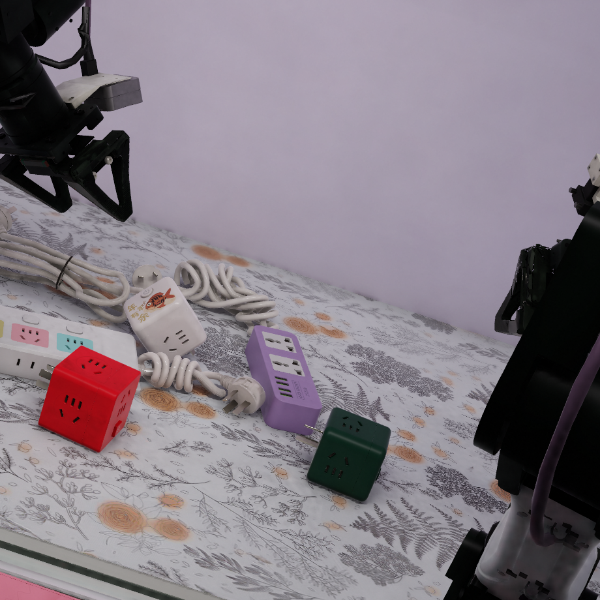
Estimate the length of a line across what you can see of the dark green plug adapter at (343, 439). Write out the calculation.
Physical size ≈ 7.2 cm
Endpoints: (325, 487), (354, 413)
Apparent size = √((354 - 325)² + (487 - 413)²) = 79 px
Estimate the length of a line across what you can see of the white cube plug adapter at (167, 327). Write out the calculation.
Physical size ≈ 7.6 cm
Endpoints: (143, 290), (185, 354)
Apparent size = √((185 - 143)² + (354 - 290)²) = 77 px
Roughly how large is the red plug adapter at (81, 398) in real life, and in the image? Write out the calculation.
Physical size ≈ 7.9 cm
Endpoints: (64, 437), (102, 354)
Apparent size = √((102 - 64)² + (437 - 354)²) = 91 px
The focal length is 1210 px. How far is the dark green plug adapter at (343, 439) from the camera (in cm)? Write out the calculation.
Distance = focal length × physical size / apparent size = 1210 × 7.2 / 79 = 110.3 cm
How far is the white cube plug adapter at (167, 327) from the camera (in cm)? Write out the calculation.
Distance = focal length × physical size / apparent size = 1210 × 7.6 / 77 = 119.4 cm
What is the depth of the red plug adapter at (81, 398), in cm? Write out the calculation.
Distance = focal length × physical size / apparent size = 1210 × 7.9 / 91 = 105.0 cm
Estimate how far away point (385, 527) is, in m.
1.052
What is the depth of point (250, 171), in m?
1.487
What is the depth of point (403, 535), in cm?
104.9
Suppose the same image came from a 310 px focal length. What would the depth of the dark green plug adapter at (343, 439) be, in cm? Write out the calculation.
Distance = focal length × physical size / apparent size = 310 × 7.2 / 79 = 28.3 cm
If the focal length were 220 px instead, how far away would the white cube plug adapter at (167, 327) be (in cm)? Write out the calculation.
Distance = focal length × physical size / apparent size = 220 × 7.6 / 77 = 21.7 cm
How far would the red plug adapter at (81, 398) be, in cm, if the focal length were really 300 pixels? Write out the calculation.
Distance = focal length × physical size / apparent size = 300 × 7.9 / 91 = 26.0 cm
